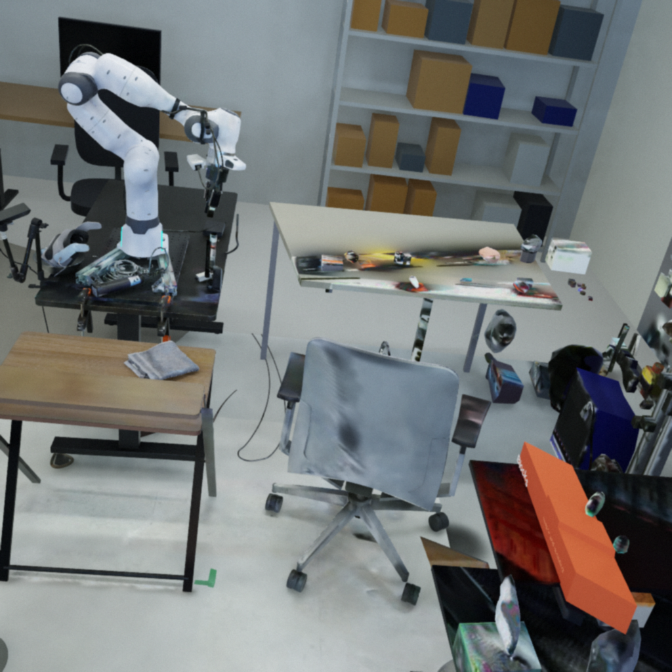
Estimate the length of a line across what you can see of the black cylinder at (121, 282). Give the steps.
Actual size ≈ 26.3 cm
Endpoints: (91, 291), (164, 271)
Apparent size = √((164 - 91)² + (291 - 271)²) = 76 px
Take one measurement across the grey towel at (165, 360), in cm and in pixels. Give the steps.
Actual size ≈ 18.0 cm
Endpoints: (130, 369), (186, 355)
Apparent size = √((186 - 130)² + (369 - 355)²) = 58 px
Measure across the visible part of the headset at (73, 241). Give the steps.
Actual size ≈ 24.8 cm
Endpoints: (46, 263), (98, 222)
Apparent size = √((98 - 46)² + (263 - 222)²) = 66 px
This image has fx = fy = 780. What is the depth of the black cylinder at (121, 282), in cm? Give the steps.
Distance from the camera = focal length × actual size / apparent size = 780 × 26.3 / 76 = 269.9 cm
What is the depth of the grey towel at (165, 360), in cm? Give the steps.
Distance from the camera = focal length × actual size / apparent size = 780 × 18.0 / 58 = 242.1 cm
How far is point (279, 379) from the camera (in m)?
3.766
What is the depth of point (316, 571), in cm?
274.9
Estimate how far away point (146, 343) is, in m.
2.568
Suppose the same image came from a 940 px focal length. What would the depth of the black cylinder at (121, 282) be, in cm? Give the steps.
Distance from the camera = focal length × actual size / apparent size = 940 × 26.3 / 76 = 325.3 cm
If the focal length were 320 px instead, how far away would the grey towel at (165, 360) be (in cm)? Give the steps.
Distance from the camera = focal length × actual size / apparent size = 320 × 18.0 / 58 = 99.3 cm
